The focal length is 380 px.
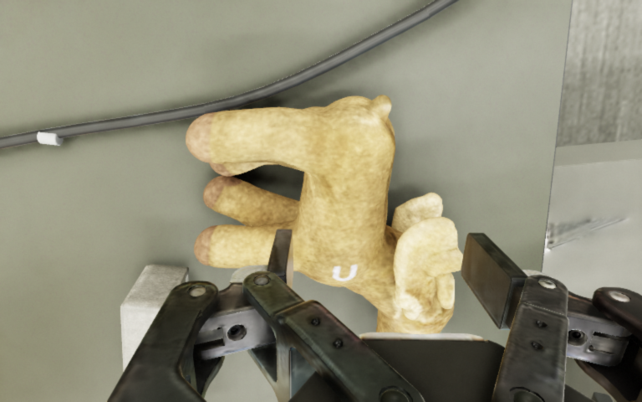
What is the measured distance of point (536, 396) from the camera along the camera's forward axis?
74mm

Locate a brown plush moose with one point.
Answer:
[380,255]

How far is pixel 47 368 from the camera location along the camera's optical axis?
29.9 cm

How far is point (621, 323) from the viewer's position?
0.11m

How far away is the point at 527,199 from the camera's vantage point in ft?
0.86

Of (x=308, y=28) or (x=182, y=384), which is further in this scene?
(x=308, y=28)

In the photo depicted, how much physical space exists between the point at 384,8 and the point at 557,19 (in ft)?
0.34

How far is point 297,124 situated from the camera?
186mm

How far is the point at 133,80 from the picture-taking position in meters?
0.23

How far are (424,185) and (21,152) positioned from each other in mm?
261

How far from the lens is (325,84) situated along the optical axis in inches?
9.04

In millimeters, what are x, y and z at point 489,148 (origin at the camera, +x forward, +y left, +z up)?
(248, -111, 34)

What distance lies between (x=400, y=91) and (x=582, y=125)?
100.0 cm

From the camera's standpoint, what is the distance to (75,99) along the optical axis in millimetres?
228

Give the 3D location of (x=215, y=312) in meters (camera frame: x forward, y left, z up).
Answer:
(0.110, 0.031, -0.033)

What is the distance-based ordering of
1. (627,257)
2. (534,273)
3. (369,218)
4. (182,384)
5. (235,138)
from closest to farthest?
(182,384) < (534,273) < (235,138) < (369,218) < (627,257)

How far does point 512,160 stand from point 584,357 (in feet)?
0.53

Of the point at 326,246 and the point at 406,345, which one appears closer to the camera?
the point at 406,345
